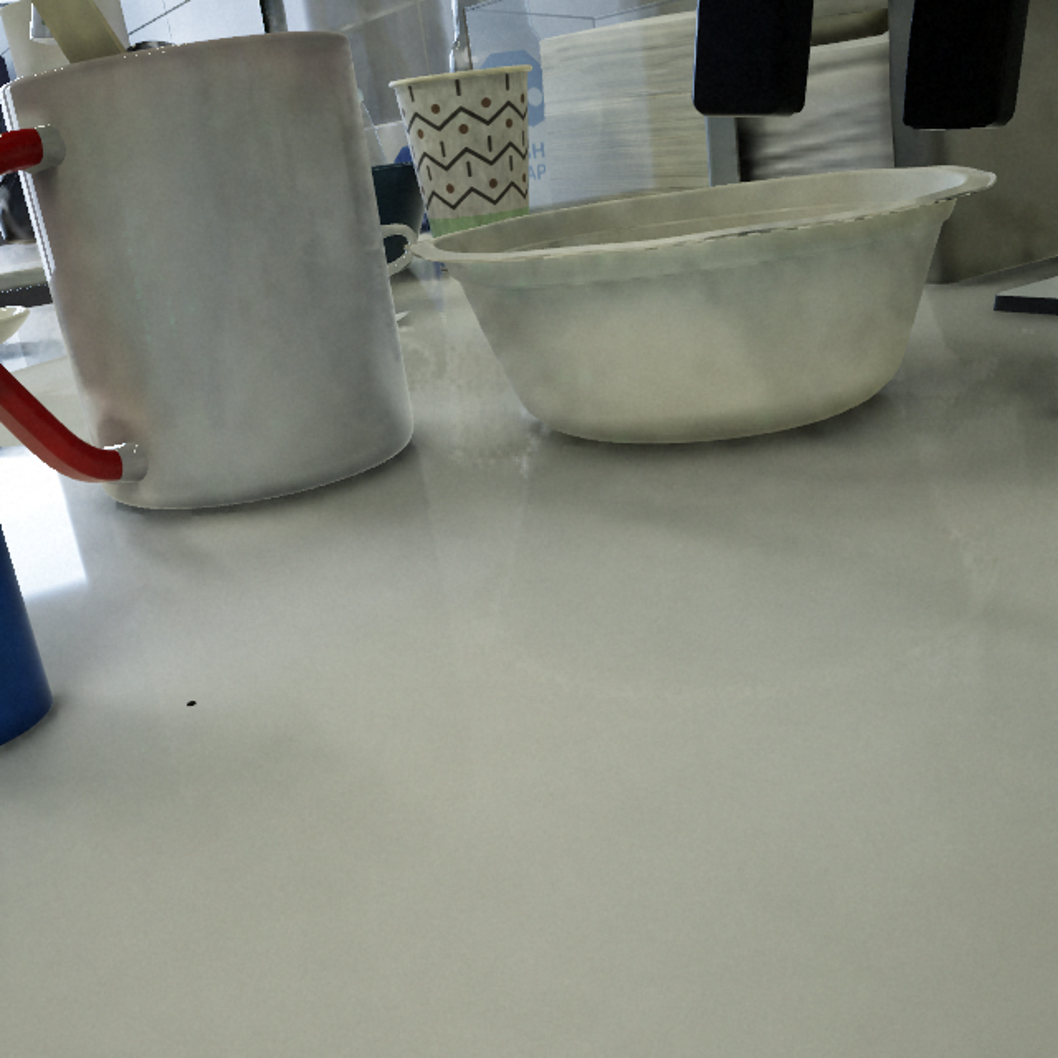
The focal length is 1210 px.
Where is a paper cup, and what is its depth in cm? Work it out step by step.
Location: (450, 123)
Opposite edges: (413, 159), (528, 131)
Apparent span = √((528 − 413)² + (159 − 131)²) = 118 px
Real span ≈ 7.2 cm
Depth = focal length × real span ÷ apparent span = 1210 × 7.2 ÷ 118 = 73.8 cm
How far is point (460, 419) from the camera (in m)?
0.371
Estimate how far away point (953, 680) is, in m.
0.171
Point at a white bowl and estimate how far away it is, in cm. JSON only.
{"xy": [835, 323], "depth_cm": 28.2}
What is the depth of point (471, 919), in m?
0.134
